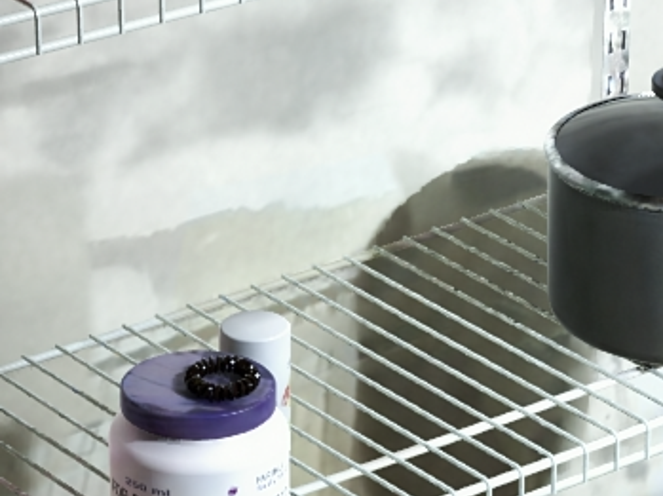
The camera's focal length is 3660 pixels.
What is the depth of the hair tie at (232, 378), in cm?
207.1
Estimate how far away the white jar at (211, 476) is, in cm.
211.8
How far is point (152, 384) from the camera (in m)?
2.13
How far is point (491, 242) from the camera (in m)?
2.60
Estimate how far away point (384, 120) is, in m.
2.49
